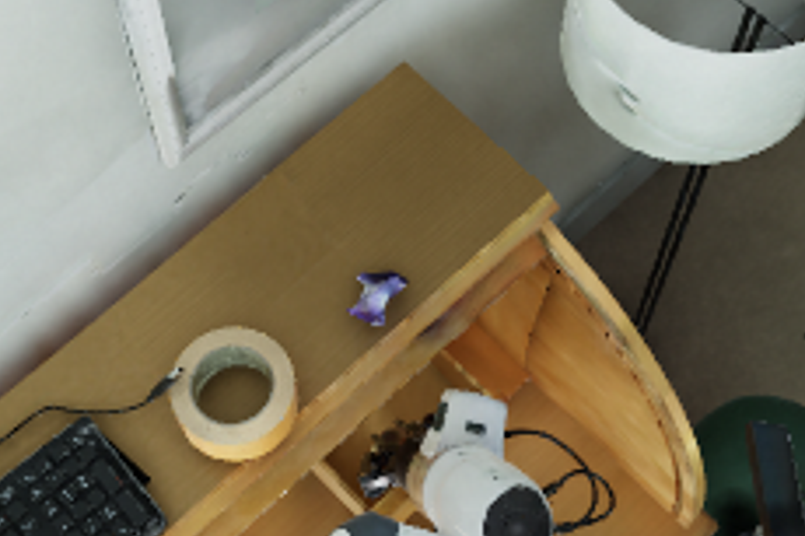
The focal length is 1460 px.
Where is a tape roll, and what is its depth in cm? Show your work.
Pixel: (257, 345)
Endpoints: (206, 335), (264, 451)
Size in pixels = √((264 - 206)² + (451 - 335)²) = 130 px
Actual size ≈ 12.3 cm
Distance from the camera = focal length · actual size / size in pixels = 1460 · 12.3 / 130 = 138.1 cm
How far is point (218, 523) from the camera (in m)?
1.417
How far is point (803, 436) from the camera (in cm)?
222.2
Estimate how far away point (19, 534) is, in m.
1.347
